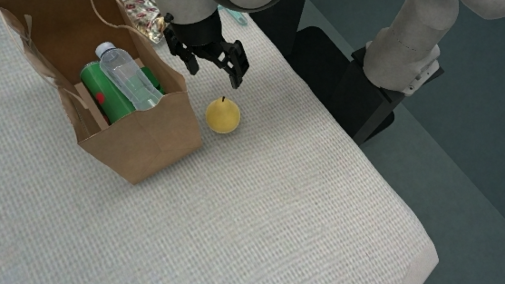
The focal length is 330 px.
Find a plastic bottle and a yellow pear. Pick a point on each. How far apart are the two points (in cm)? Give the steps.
Plastic bottle: at (143, 94), depth ≈ 62.6 cm
Yellow pear: at (221, 118), depth ≈ 67.0 cm
Gap across the image ≈ 14.8 cm
Depth gap = 67.0 - 62.6 = 4.4 cm
Distance = √(gap across the image² + depth gap²) = √(14.8² + 4.4²) = 15.4 cm
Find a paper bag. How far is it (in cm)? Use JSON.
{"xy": [56, 9], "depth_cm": 57.1}
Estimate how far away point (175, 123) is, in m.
0.550
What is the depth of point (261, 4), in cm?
35.2
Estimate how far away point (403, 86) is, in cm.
82.6
